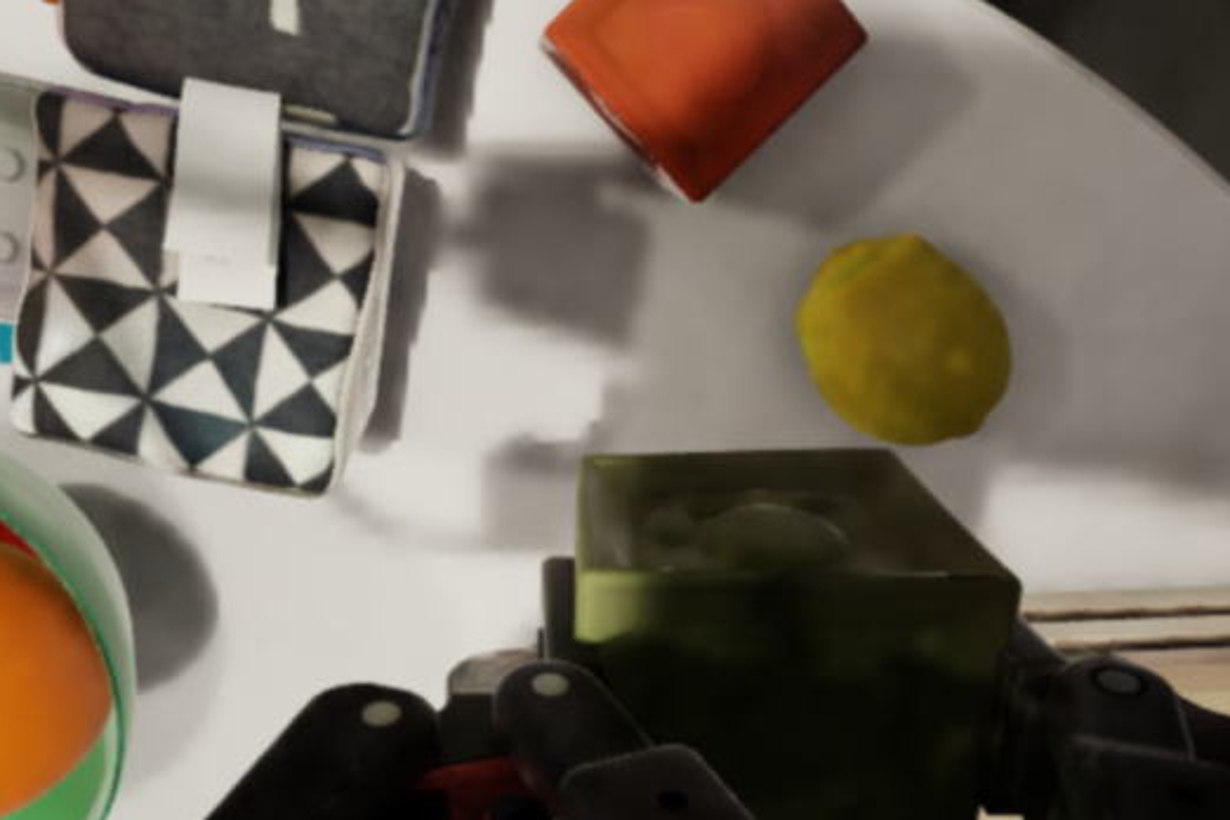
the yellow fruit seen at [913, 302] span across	6 cm.
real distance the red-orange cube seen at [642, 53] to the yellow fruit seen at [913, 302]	9 cm.
